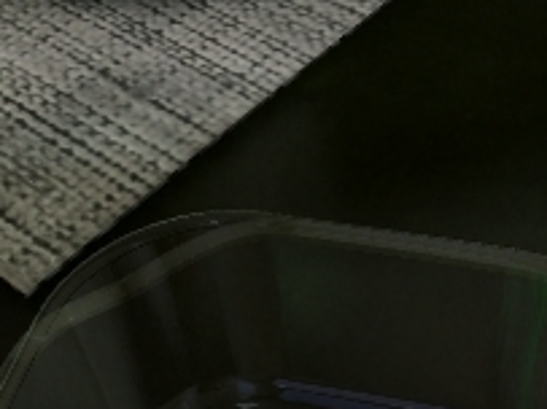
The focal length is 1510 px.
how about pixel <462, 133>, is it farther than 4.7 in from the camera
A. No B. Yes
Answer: B
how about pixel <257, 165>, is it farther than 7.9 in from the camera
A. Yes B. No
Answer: A
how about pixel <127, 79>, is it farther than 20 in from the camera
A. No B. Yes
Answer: A
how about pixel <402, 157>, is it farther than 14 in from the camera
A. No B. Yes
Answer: A
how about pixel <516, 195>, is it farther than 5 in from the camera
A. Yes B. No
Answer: A
